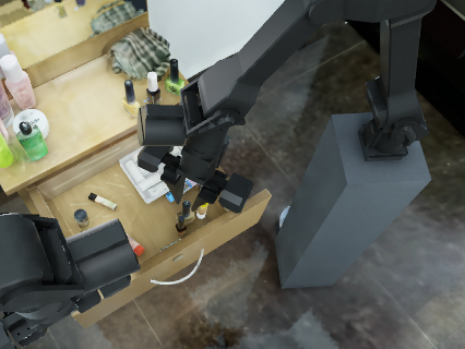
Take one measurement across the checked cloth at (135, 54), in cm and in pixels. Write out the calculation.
True size ≈ 11.9 cm
Endpoints: (106, 54), (171, 54)
Size in pixels = 171 - 106 = 65 px
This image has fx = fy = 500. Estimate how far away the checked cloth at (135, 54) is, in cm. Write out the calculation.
Distance from the camera = focal length × true size / size in pixels = 500 × 11.9 / 65 = 91.5 cm
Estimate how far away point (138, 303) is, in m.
1.38
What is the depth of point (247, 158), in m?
1.58
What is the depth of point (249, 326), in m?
1.35
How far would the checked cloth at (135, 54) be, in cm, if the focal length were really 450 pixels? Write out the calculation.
Distance from the camera = focal length × true size / size in pixels = 450 × 11.9 / 65 = 82.4 cm
